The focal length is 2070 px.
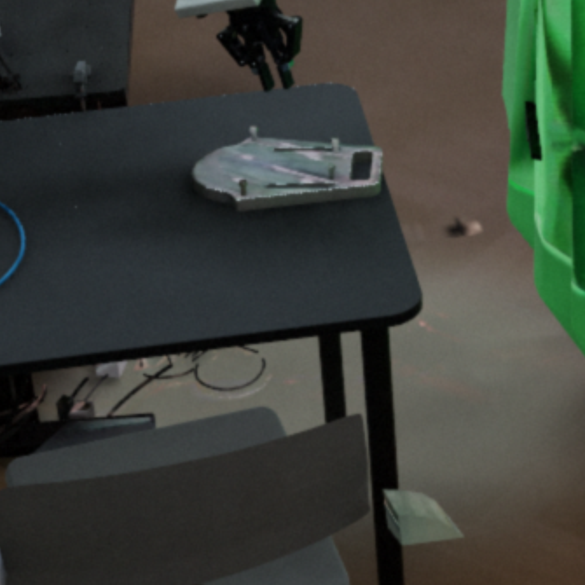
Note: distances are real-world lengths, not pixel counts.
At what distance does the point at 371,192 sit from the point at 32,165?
0.54 metres

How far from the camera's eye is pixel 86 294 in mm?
2844

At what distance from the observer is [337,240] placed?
9.568 ft

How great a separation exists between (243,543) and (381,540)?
455 millimetres

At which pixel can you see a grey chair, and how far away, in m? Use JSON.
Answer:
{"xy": [245, 545], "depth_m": 2.565}

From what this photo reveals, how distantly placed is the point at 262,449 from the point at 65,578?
1.094 ft

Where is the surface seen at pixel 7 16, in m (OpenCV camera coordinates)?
(-0.492, -0.477, 3.583)

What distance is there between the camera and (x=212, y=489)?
2440mm

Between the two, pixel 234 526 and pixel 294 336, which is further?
pixel 294 336

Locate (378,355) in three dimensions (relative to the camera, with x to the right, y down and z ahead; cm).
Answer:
(11.6, 8.5, 279.8)

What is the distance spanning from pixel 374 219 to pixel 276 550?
22.66 inches

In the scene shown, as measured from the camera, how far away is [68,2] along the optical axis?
361.4cm

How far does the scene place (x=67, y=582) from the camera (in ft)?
8.40

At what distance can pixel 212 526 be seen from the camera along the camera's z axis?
2507 mm

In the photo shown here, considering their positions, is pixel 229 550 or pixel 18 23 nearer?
pixel 229 550

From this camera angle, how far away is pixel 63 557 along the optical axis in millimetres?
2515

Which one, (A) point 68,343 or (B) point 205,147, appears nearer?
(A) point 68,343

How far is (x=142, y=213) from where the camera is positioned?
3.02m
